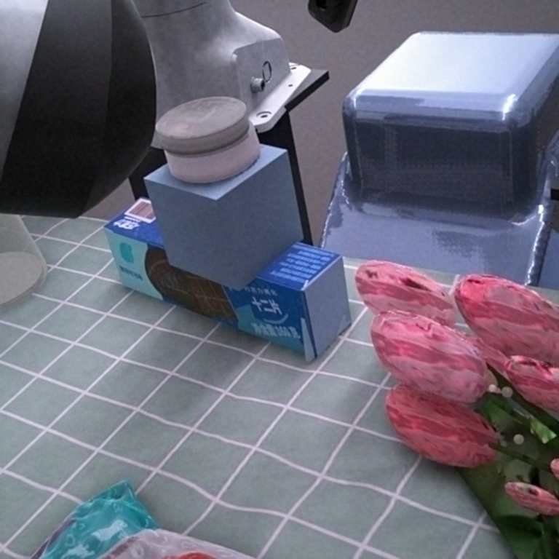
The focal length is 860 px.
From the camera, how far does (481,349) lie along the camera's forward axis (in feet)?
1.704

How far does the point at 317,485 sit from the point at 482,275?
6.19 inches

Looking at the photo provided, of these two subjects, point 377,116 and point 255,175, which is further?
point 377,116

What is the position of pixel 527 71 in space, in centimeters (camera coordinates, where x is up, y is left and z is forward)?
(20.9, -24.9, 86.1)

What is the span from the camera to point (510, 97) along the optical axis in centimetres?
82.1

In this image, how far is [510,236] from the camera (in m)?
0.868

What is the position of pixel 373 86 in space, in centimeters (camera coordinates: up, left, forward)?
(20.1, -9.9, 89.7)

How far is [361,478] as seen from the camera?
19.81 inches

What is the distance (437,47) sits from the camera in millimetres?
956

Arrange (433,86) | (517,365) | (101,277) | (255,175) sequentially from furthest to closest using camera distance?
(433,86) > (101,277) > (255,175) > (517,365)

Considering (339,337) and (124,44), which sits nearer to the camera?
(124,44)

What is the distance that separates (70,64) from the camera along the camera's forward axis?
287mm

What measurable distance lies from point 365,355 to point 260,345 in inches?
3.12

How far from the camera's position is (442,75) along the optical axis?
0.890 meters

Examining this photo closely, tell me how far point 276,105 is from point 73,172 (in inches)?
26.22

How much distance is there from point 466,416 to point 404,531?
0.071m

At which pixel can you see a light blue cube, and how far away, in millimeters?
(199, 230), 573 millimeters

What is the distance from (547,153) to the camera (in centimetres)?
86.7

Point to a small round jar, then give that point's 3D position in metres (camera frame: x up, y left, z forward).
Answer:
(223,124), at (0.098, 0.036, 0.543)
